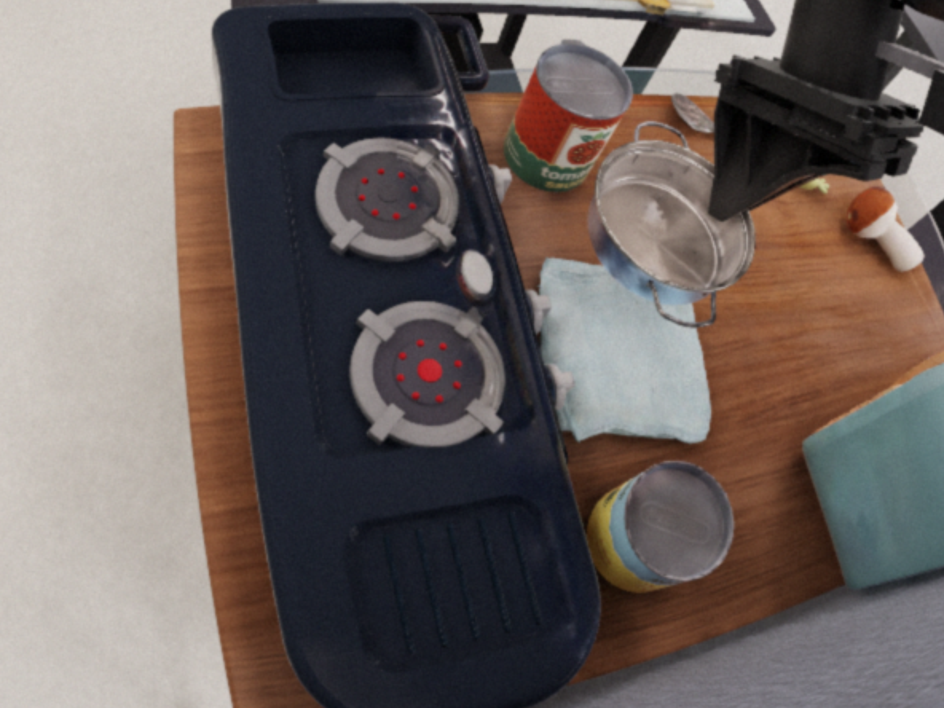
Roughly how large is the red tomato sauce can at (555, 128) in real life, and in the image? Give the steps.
True span ~ 10.3 cm
Opposite edges: (524, 181), (601, 52)
Span in pixels = sqrt((601 - 524)**2 + (181 - 52)**2) = 150 px
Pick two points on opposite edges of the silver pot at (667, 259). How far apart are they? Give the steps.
True span ~ 9.8 cm
Opposite edges: (602, 162), (730, 285)
Span in pixels = sqrt((730 - 602)**2 + (285 - 162)**2) = 178 px
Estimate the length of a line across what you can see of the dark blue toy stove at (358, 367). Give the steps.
True span ~ 15.8 cm
Opposite edges: (244, 381), (538, 346)
Span in pixels = sqrt((538 - 244)**2 + (381 - 346)**2) = 296 px
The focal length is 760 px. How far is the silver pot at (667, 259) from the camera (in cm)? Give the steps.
Depth = focal length * true span / span in pixels = 760 * 9.8 / 178 = 41.8 cm
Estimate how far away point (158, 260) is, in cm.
115.9
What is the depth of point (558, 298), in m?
0.472
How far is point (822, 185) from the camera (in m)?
0.584
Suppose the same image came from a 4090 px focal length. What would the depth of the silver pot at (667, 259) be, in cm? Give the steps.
Depth = focal length * true span / span in pixels = 4090 * 9.8 / 178 = 225.2 cm
